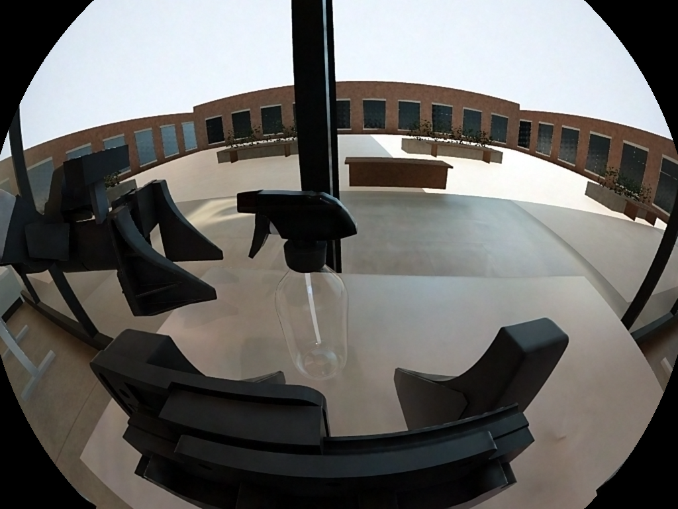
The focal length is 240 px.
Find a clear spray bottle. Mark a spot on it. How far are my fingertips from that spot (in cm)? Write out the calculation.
Where the fingertips would meet: at (339, 376), depth ≈ 14.6 cm
Clear spray bottle: at (310, 296), depth ≈ 17.6 cm
Forward = object depth − fingertip depth = 17.6 − 14.6 = 3.0 cm
Right of the fingertips ≈ -2.1 cm
Down from the fingertips ≈ -4.9 cm
Total distance = √(forward² + right² + down²) = √(3.0² + (-2.1)² + (-4.9)²) = 6.1 cm
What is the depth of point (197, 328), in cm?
29.4
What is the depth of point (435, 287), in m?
0.360
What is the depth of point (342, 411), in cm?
20.2
